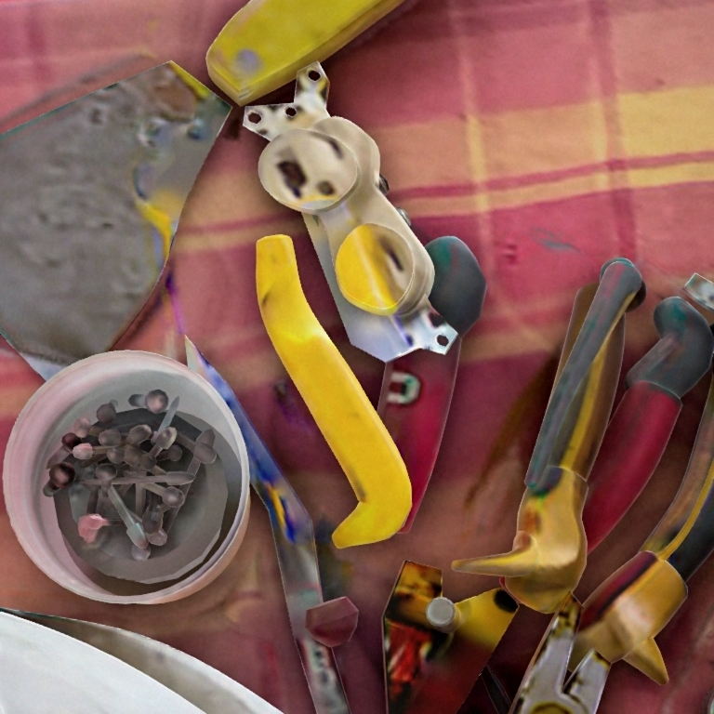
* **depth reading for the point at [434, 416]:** 82.3 cm
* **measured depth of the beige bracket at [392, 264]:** 82.5 cm
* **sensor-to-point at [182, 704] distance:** 74.4 cm
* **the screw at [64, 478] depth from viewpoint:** 79.3 cm
